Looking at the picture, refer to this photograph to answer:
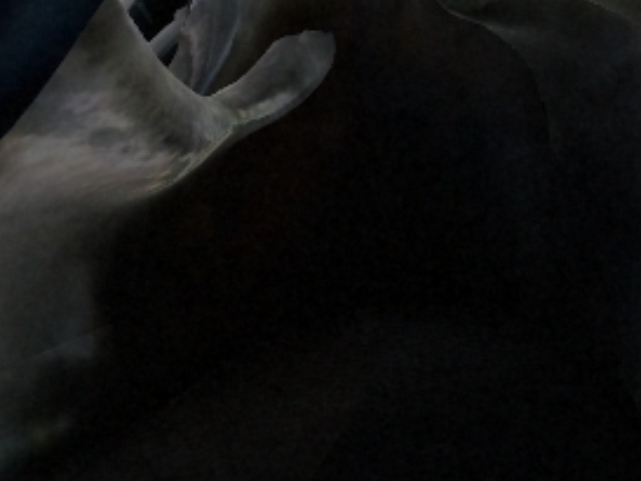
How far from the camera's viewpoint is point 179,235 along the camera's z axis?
0.247ft

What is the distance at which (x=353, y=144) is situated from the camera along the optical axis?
0.097 m

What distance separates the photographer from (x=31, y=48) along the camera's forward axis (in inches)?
0.85

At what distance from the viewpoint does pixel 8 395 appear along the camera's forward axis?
5.0cm

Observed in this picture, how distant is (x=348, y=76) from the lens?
9.2cm

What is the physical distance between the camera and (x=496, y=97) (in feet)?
0.251

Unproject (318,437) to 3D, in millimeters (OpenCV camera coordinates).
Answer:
(-1, 24, 53)

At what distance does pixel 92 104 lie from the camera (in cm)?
3.6

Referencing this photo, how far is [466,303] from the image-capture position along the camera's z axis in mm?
95

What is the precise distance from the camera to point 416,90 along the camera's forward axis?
8.8cm
